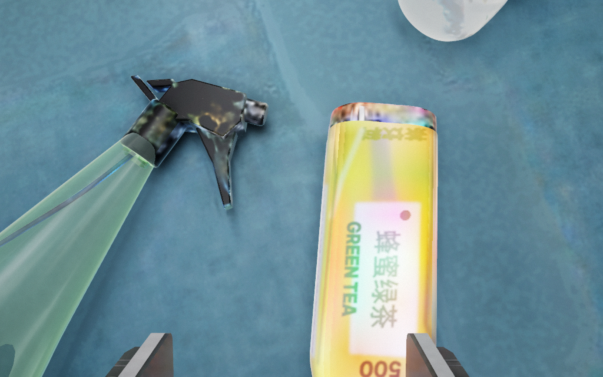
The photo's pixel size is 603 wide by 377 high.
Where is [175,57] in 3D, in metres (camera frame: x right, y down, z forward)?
(-0.087, -0.090, 0.355)

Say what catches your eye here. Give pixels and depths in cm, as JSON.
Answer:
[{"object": "yellow tea bottle", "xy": [378, 201], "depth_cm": 26.4}]

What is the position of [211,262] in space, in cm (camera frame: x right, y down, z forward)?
(-5.6, 4.6, 32.0)

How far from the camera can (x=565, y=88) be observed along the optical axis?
0.344m

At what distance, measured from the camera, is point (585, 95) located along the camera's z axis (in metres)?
0.342

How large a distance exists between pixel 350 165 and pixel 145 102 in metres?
0.158

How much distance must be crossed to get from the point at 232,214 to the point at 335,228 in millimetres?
88

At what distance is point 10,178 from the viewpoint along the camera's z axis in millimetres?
336

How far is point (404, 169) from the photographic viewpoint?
269mm

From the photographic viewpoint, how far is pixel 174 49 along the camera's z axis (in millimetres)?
357

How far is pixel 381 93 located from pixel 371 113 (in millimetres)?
74

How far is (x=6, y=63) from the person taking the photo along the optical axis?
14.02 inches

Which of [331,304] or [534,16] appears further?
[534,16]

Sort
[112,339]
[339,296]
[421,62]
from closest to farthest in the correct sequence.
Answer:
[339,296], [112,339], [421,62]

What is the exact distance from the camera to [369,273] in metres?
0.255

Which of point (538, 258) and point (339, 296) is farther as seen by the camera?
point (538, 258)

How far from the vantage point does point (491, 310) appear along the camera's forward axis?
31.0 centimetres

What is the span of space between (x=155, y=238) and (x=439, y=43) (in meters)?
0.230
